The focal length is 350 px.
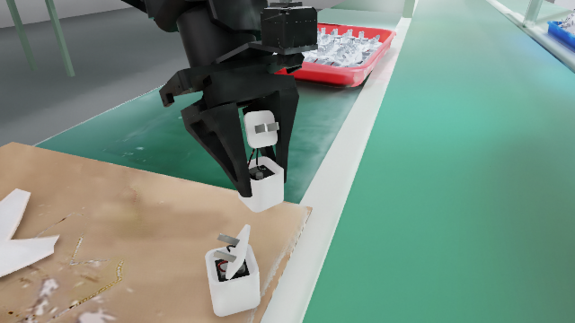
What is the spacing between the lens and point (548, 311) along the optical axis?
0.252 m

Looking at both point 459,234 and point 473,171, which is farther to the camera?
point 473,171

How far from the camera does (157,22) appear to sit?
0.276 metres

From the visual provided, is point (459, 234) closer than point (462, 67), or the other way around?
point (459, 234)

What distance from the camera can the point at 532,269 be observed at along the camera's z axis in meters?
0.286

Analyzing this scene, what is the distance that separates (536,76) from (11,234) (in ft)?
3.104

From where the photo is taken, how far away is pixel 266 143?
0.899ft

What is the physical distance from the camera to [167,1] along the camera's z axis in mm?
246

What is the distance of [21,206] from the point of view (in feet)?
1.029

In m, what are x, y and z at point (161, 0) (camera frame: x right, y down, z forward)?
(-0.092, -0.118, 0.254)

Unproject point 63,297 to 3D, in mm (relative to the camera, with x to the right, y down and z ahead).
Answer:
(-155, 94, 240)

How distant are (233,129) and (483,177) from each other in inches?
12.34

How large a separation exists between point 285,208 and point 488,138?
1.119 ft

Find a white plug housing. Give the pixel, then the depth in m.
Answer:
(269, 184), 0.278 m

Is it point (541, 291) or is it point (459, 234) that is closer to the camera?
point (541, 291)

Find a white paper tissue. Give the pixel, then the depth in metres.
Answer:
[15,209], 0.311 metres

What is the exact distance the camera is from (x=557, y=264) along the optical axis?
29.2cm

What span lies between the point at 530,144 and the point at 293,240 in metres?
0.391

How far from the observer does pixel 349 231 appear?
32.0cm
